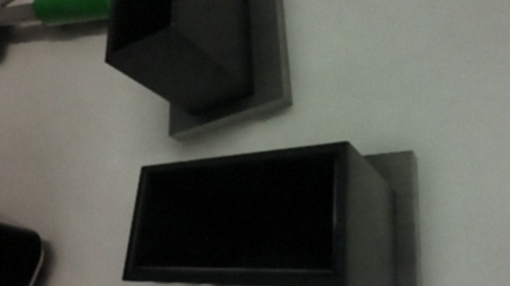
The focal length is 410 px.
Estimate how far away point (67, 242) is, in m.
0.159
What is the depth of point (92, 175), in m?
0.164
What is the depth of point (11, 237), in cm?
14.2
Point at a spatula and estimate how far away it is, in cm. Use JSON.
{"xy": [57, 9], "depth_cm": 18.7}
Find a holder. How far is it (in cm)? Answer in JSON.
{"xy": [205, 49], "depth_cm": 10.9}
